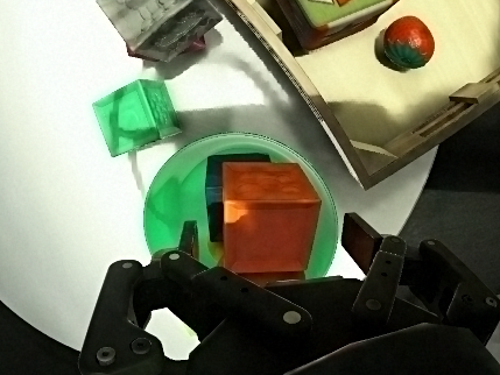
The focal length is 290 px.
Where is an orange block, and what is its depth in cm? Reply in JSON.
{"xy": [289, 211], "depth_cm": 15.9}
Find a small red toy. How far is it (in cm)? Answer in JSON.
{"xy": [408, 46], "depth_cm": 15.8}
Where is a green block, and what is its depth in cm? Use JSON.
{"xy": [124, 121], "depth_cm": 23.5}
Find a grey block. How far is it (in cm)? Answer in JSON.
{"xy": [141, 1], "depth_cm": 14.3}
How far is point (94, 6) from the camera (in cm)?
24.6
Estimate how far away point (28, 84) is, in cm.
30.1
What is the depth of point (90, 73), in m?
0.278
